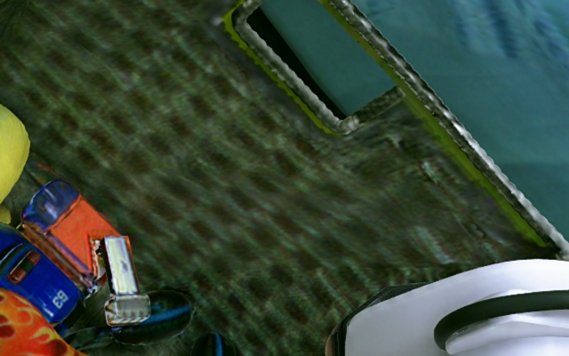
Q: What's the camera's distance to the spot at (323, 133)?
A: 873 millimeters
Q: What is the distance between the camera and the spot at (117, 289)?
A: 971 millimeters
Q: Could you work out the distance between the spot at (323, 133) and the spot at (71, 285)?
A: 222 millimeters
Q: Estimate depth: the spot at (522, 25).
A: 947 millimeters
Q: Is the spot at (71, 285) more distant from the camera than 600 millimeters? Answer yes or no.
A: Yes
